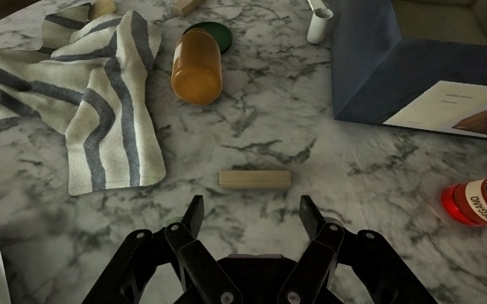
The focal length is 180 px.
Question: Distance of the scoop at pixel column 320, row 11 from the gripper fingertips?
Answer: That's about 31cm.

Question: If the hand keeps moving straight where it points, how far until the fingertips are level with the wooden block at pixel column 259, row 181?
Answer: The wooden block at pixel column 259, row 181 is 2cm ahead.

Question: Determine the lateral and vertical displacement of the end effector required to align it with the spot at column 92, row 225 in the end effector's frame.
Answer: 17cm to the left and 4cm down should do it.

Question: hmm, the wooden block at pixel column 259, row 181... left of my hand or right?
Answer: Right, no doubt.

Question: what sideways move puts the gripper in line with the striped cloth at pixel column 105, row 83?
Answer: 18cm to the left to line up with the striped cloth at pixel column 105, row 83.

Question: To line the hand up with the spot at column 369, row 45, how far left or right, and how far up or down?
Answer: Slide 12cm to the right and 14cm up.

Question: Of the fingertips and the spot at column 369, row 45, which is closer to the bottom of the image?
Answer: The fingertips are nearer the bottom of the image than the spot at column 369, row 45.

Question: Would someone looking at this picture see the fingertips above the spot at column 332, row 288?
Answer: Yes.

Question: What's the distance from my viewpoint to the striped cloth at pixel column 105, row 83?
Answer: Looks like 23cm.

